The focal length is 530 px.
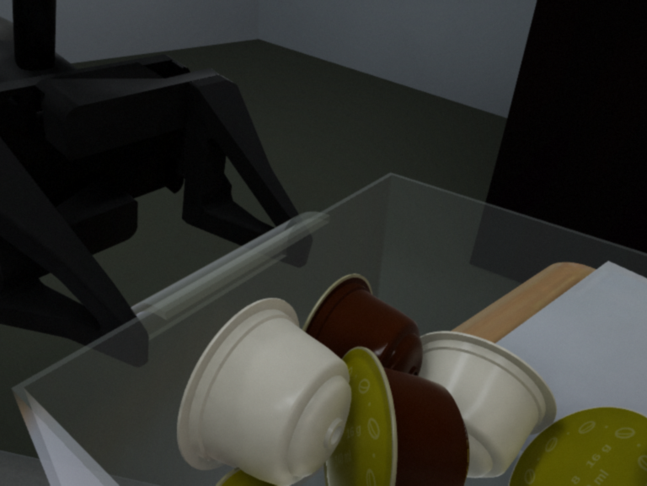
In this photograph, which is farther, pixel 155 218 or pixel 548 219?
pixel 155 218

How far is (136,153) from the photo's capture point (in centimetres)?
23.2

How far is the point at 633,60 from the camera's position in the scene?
40.73 inches

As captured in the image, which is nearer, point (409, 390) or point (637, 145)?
point (409, 390)

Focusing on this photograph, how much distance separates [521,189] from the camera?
4.094ft

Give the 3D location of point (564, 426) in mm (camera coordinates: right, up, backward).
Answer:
(84, -64, -189)

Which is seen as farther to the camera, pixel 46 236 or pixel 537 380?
pixel 537 380

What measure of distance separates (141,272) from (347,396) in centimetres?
123.9

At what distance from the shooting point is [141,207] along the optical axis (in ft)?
5.190

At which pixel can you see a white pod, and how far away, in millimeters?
[291, 386], 139 millimeters

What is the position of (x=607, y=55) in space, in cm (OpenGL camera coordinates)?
(55.1, 36.4, -105.4)

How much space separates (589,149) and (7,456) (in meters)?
1.176

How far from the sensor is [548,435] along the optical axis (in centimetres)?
19.1

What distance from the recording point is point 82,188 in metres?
0.220

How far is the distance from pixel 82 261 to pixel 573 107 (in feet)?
3.844

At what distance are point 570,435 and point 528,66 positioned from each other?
3.618ft

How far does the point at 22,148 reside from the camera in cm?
18.8

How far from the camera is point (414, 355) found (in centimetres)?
18.7
